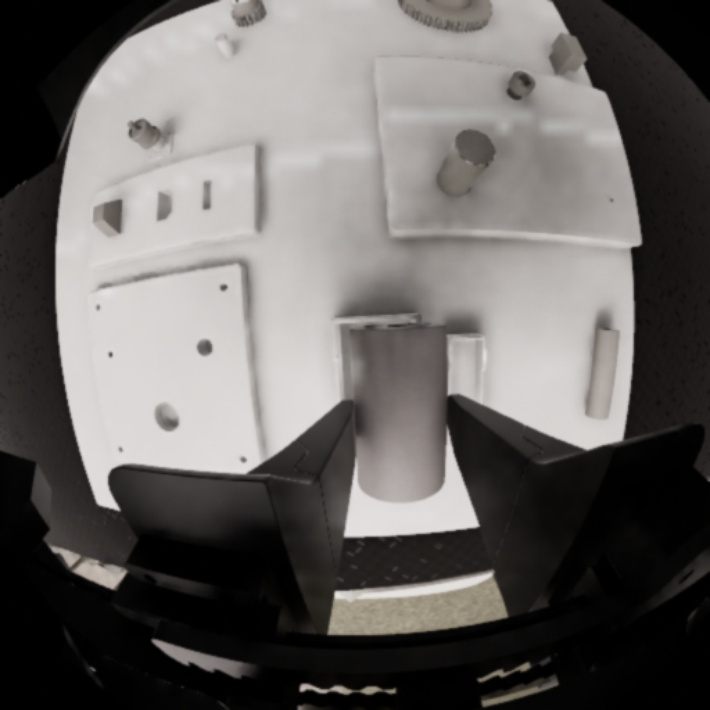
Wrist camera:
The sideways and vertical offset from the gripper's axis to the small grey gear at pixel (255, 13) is 8.0 centimetres to the left and 22.2 centimetres up.
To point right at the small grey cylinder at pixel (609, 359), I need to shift 12.2 centimetres to the right and 0.6 centimetres up.
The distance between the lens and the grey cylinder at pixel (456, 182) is 12.0 centimetres.
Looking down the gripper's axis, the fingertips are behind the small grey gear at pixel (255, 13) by 9.2 centimetres.
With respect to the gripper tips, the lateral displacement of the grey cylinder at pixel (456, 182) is 2.8 centimetres to the right.
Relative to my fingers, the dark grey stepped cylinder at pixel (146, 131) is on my left.
